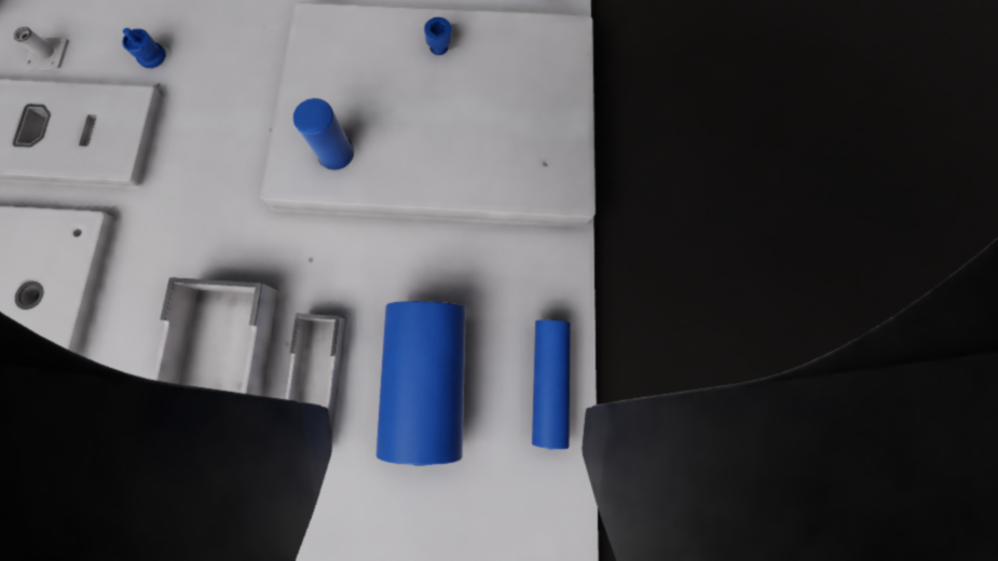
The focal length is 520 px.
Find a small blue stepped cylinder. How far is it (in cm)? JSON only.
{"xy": [153, 56], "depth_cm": 26.2}
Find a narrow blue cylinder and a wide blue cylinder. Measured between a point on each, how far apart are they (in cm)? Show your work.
Narrow blue cylinder: pixel (546, 338), depth ≈ 21.2 cm
Wide blue cylinder: pixel (427, 378), depth ≈ 19.0 cm
Gap in the image plane ≈ 4.8 cm
Depth gap = 21.2 - 19.0 = 2.2 cm
Total distance = √(gap in the image plane² + depth gap²) = √(4.8² + 2.2²) = 5.3 cm
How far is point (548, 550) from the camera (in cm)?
20.3
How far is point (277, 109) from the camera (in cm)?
24.4
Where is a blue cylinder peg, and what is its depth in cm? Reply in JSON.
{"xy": [336, 150], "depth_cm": 22.0}
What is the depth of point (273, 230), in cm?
24.1
